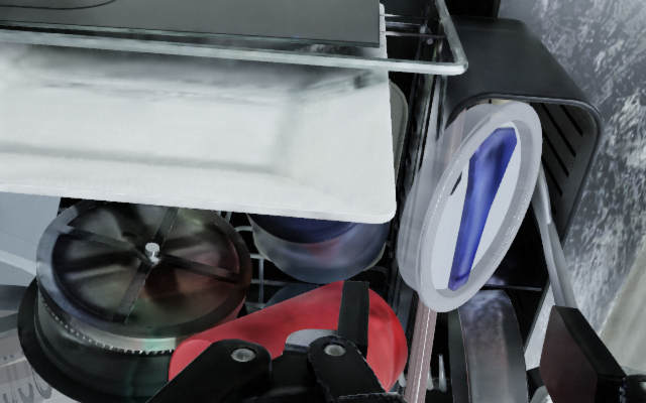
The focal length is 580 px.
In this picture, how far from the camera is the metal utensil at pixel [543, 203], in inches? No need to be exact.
10 in.
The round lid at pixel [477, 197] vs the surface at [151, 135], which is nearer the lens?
The surface at [151, 135].
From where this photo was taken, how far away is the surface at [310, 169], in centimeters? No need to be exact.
18 cm.
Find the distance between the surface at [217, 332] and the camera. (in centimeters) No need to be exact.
22 cm.
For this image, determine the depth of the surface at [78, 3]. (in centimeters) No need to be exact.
24 cm.
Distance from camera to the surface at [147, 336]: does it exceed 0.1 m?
Yep.
